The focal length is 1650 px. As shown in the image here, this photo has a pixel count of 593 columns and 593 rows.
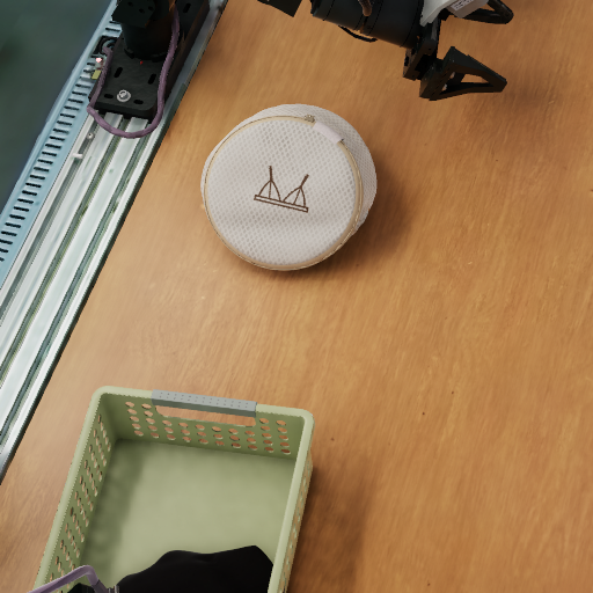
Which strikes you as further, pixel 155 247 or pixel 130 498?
pixel 155 247

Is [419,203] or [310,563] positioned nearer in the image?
[310,563]

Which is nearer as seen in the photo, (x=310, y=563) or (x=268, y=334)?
(x=310, y=563)

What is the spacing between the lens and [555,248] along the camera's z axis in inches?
65.17

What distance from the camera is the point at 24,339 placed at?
164.6cm

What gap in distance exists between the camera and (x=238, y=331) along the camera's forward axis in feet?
5.351

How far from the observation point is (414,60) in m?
1.652

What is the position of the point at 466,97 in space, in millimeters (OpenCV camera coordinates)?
(183, -214, 1781)

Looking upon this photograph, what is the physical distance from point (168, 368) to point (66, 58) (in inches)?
17.75

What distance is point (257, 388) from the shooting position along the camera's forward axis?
5.219 feet

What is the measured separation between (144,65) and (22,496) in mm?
522

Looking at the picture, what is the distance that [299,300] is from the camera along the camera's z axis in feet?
5.401

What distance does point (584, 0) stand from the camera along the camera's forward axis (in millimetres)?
1848

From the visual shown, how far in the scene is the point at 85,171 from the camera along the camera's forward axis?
5.794 ft

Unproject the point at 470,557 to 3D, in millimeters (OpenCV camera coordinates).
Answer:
(155, 233, 1469)

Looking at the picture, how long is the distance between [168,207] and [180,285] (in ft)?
0.336

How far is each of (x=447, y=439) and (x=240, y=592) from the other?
0.814 ft
